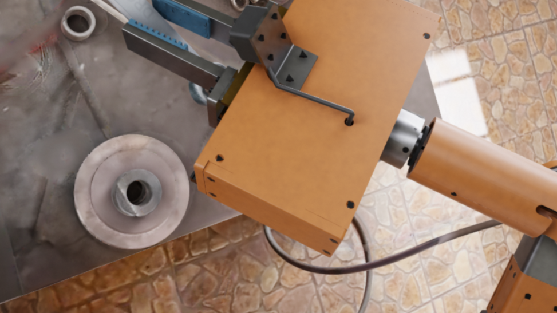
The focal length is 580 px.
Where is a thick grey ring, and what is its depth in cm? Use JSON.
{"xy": [122, 185], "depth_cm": 52.1}
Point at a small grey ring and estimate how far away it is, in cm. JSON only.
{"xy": [72, 36], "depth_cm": 56.1}
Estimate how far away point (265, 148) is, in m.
0.312
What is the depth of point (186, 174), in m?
0.571
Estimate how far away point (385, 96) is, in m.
0.332
